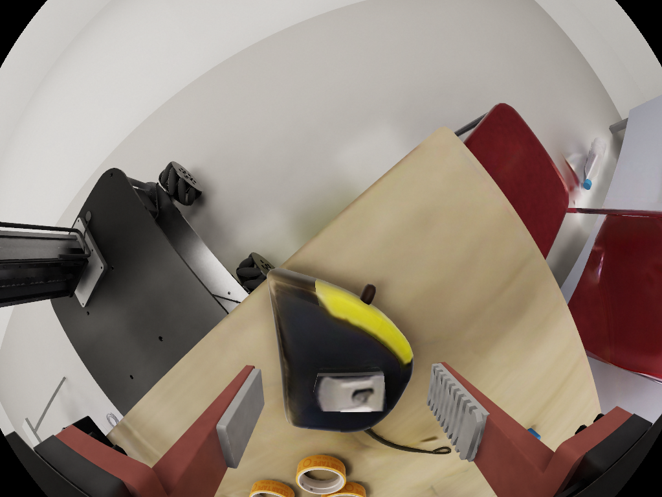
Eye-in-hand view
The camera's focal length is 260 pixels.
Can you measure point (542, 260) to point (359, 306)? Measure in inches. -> 5.6 inches
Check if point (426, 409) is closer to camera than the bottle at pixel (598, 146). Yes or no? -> Yes
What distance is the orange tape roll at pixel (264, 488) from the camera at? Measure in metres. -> 0.129 metres
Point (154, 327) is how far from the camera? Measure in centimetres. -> 48.1 centimetres
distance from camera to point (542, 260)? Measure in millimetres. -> 140 millimetres
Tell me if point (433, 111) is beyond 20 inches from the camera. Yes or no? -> Yes
